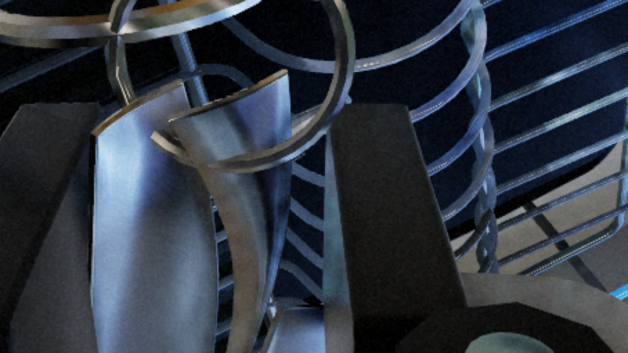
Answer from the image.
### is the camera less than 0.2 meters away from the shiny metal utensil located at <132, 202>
yes

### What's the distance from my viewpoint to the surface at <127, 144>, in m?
roughly 0.082 meters

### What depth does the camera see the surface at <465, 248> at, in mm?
roughly 346 millimeters

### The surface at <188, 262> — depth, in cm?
roughly 9.4 centimeters

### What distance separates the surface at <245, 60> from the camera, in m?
roughly 0.365 meters

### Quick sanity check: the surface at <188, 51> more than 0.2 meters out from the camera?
yes

